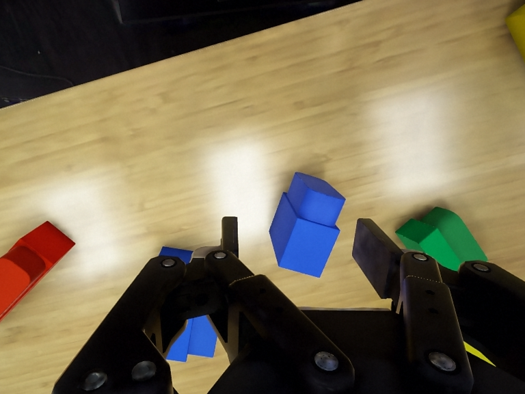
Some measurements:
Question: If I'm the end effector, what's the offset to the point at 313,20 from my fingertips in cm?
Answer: 2.5 cm right, 11.7 cm up, 11.1 cm forward

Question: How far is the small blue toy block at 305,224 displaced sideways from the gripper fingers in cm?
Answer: 1.5 cm right

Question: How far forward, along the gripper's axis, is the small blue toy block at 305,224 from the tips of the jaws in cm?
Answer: Approx. 4.2 cm

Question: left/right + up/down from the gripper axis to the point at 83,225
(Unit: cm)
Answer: 16.5 cm left, 4.4 cm down

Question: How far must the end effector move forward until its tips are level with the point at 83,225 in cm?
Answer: Approx. 10.2 cm

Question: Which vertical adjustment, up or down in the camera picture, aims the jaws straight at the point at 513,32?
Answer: Up

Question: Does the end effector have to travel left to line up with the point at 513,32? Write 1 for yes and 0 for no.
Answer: 0

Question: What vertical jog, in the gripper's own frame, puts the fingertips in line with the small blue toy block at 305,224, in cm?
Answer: 1.4 cm down

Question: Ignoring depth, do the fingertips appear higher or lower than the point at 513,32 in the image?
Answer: Lower

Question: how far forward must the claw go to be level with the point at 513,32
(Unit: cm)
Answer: Approx. 10.9 cm

